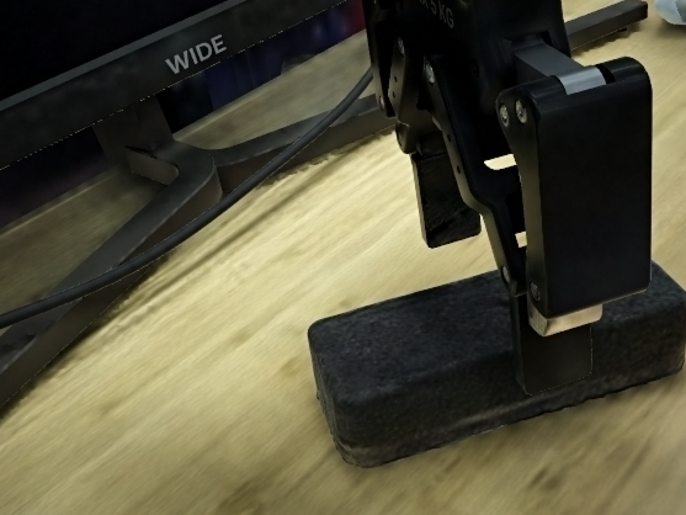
From where the picture was taken, the spot at pixel (136, 196) is about 19 in away.
From the look of it, the spot at pixel (666, 396) is 12 in from the camera.
The camera sees the spot at pixel (31, 14) at a depth of 15 in.
From the viewpoint of this photo, the spot at pixel (49, 58) is 15 in away.
The actual distance between the spot at pixel (49, 58) and the spot at pixel (240, 415) is close to 7 in.
Between the spot at pixel (666, 396) and the spot at pixel (652, 319), the distance is 1 in.
From the look of it, the spot at pixel (157, 145) is 19 in from the camera.
